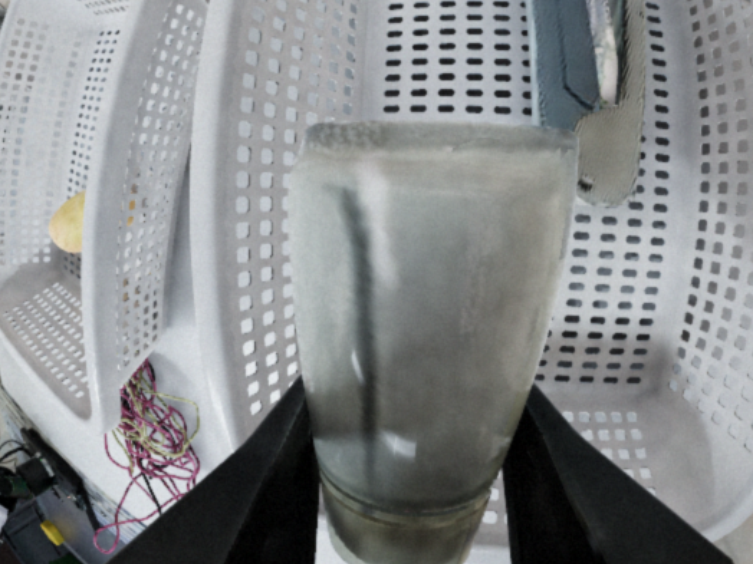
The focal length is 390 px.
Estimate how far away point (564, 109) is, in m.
0.161
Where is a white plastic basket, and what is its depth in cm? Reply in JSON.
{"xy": [713, 472], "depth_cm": 12.6}
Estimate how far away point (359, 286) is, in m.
0.064
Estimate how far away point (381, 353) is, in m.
0.064
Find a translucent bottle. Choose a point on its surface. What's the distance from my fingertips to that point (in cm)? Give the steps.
Where the fingertips would meet: pixel (411, 389), depth ≈ 10.2 cm
Translucent bottle: pixel (385, 244), depth ≈ 6.1 cm
Ahead = object depth − fingertip depth = 6.1 − 10.2 = -4.1 cm
Right of the fingertips ≈ -0.5 cm
Down from the fingertips ≈ -4.0 cm
Distance = √(ahead² + right² + down²) = √((-4.1)² + (-0.5)² + (-4.0)²) = 5.7 cm
